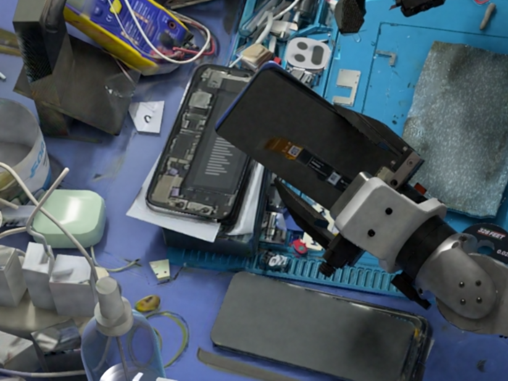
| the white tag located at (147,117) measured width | 0.03 m. |
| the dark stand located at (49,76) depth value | 1.38 m. |
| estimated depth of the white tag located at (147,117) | 1.46 m. |
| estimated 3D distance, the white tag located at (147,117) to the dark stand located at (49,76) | 0.11 m. |
